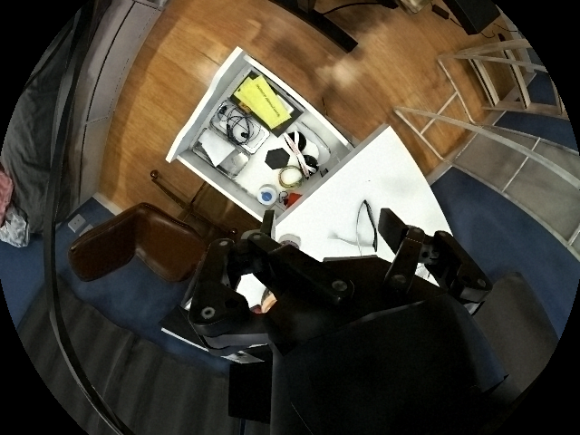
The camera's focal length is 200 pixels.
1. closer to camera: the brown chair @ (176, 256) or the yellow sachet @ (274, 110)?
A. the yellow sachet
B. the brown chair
A.
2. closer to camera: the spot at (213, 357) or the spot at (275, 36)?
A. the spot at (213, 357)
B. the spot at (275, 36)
B.
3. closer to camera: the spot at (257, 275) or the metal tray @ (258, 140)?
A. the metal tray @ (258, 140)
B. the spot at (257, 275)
B.
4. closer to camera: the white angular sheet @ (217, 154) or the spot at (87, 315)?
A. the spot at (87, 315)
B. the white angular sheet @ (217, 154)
B.
